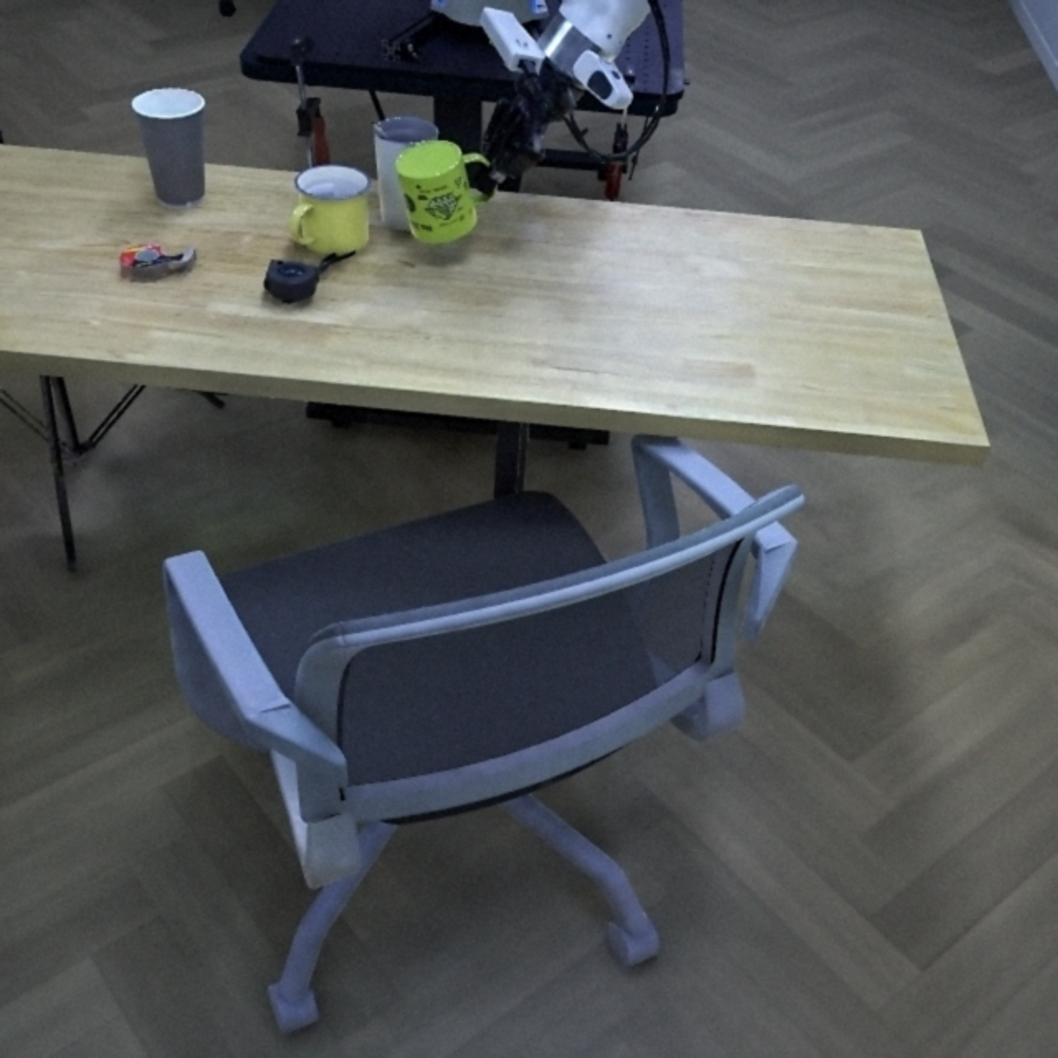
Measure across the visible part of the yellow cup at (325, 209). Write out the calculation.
Physical size ≈ 9.6 cm
Edges: (294, 209), (368, 211)
Size in pixels = √((368 − 294)² + (211 − 209)²) = 74 px
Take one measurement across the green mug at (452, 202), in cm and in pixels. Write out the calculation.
Physical size ≈ 12.0 cm
Edges: (437, 140), (461, 236)
Size in pixels = √((461 − 437)² + (236 − 140)²) = 99 px
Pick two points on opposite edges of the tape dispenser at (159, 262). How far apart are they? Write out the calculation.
Physical size ≈ 9.3 cm
Edges: (119, 262), (196, 262)
Size in pixels = 196 − 119 = 77 px
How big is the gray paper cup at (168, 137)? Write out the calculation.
Physical size ≈ 15.4 cm
Edges: (168, 89), (168, 207)
Size in pixels = 207 − 89 = 118 px
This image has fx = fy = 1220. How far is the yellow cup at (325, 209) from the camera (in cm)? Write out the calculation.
Distance = focal length × physical size ÷ size in pixels = 1220 × 9.6 ÷ 74 = 158.3 cm
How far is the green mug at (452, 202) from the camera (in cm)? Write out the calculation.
Distance = focal length × physical size ÷ size in pixels = 1220 × 12.0 ÷ 99 = 147.9 cm
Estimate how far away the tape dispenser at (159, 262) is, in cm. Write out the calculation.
Distance = focal length × physical size ÷ size in pixels = 1220 × 9.3 ÷ 77 = 147.4 cm
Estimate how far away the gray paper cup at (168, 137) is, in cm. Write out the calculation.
Distance = focal length × physical size ÷ size in pixels = 1220 × 15.4 ÷ 118 = 159.2 cm
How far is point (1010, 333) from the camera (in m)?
2.858
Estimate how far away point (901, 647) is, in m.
2.067
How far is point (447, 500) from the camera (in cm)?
228.5
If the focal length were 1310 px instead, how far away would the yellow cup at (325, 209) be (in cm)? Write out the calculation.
Distance = focal length × physical size ÷ size in pixels = 1310 × 9.6 ÷ 74 = 169.9 cm
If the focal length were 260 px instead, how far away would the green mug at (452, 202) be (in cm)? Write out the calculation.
Distance = focal length × physical size ÷ size in pixels = 260 × 12.0 ÷ 99 = 31.5 cm
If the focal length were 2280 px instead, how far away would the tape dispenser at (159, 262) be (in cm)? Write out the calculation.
Distance = focal length × physical size ÷ size in pixels = 2280 × 9.3 ÷ 77 = 275.4 cm
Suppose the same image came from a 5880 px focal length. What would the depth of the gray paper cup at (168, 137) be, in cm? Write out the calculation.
Distance = focal length × physical size ÷ size in pixels = 5880 × 15.4 ÷ 118 = 767.4 cm
